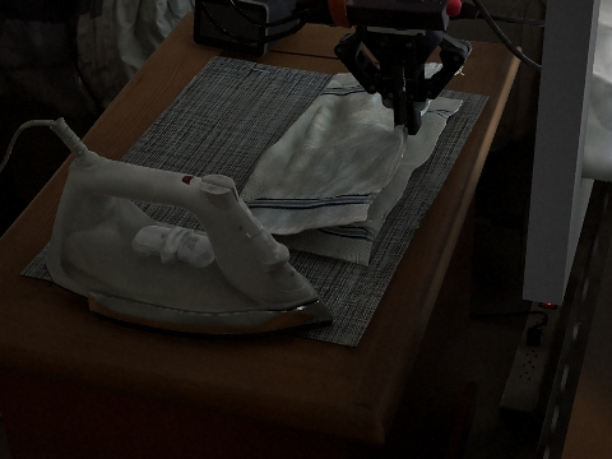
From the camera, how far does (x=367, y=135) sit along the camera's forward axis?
1.264 metres

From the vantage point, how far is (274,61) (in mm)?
1489

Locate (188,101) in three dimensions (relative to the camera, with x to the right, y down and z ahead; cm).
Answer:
(-13.1, -14.3, 141.3)

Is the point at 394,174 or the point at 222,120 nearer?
the point at 394,174

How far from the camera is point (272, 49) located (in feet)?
4.959

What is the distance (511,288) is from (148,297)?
3.755ft

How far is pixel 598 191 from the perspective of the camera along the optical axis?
2343mm

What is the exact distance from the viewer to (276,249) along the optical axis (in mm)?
1065

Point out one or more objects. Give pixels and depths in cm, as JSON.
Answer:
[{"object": "white clothes iron", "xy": [91, 242], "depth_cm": 109.6}, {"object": "black plug", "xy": [536, 337], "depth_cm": 194.5}]

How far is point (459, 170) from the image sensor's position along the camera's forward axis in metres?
1.285

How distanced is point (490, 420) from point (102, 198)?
3.108 feet

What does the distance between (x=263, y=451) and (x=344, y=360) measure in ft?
0.415

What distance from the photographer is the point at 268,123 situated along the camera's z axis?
4.503 ft

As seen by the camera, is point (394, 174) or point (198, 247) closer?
point (198, 247)

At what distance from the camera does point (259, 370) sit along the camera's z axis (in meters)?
1.051

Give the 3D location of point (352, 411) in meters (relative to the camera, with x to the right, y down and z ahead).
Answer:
(0.037, 0.144, 1.009)

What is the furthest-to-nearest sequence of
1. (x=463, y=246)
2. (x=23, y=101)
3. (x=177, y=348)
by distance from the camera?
(x=23, y=101) → (x=463, y=246) → (x=177, y=348)

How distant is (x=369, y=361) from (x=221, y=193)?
18.6 cm
